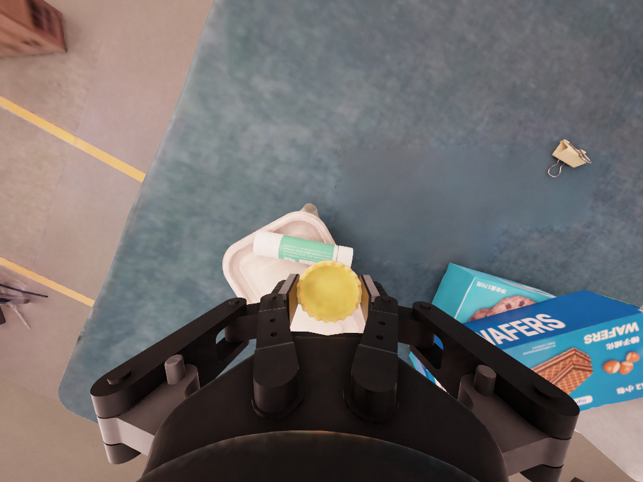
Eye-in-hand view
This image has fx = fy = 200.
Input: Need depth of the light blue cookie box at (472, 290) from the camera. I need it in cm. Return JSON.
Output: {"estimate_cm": 22.9}
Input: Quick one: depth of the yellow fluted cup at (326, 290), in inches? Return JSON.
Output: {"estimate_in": 5.9}
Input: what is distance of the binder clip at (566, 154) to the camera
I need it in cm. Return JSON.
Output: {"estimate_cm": 23.3}
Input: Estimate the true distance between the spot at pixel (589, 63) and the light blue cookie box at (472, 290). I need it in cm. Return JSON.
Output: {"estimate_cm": 29.3}
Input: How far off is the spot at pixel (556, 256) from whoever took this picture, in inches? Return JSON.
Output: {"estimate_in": 10.5}
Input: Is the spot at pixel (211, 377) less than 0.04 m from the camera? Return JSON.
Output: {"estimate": false}
